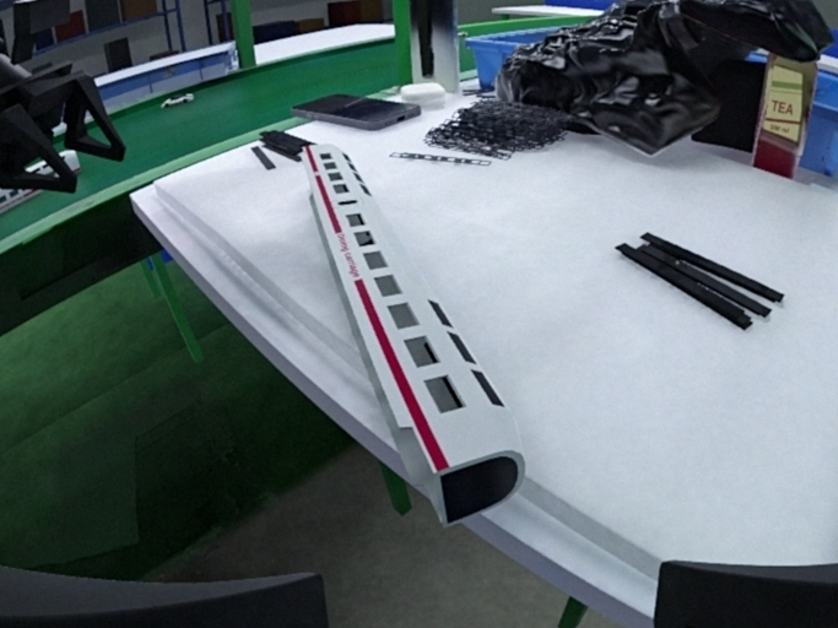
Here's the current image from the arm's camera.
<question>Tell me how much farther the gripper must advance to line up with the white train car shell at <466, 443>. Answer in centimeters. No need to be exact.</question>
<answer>Along the tool axis, the white train car shell at <466, 443> sits beyond the tool tip by 6 centimeters.</answer>
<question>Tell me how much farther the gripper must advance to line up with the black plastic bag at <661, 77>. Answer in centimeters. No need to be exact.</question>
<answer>Along the tool axis, the black plastic bag at <661, 77> sits beyond the tool tip by 30 centimeters.</answer>
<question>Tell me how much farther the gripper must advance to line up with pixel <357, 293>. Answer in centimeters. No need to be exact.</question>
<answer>Along the tool axis, pixel <357, 293> sits beyond the tool tip by 12 centimeters.</answer>
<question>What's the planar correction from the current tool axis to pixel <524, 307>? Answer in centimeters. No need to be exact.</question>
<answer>To line the gripper up with pixel <524, 307> in its own frame, it should move 2 centimeters to the right and 6 centimeters up.</answer>
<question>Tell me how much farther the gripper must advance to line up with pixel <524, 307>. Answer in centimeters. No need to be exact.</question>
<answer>Along the tool axis, pixel <524, 307> sits beyond the tool tip by 17 centimeters.</answer>
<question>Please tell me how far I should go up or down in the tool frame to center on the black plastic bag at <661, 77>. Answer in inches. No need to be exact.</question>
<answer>In the gripper frame, the vertical correction needed to align with the black plastic bag at <661, 77> is 10 inches up.</answer>
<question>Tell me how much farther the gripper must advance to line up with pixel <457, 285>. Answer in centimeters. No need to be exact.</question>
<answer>Along the tool axis, pixel <457, 285> sits beyond the tool tip by 18 centimeters.</answer>
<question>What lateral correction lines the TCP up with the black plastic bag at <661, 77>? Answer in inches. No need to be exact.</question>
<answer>The side-to-side move that centers the gripper on the black plastic bag at <661, 77> is 6 inches to the right.</answer>
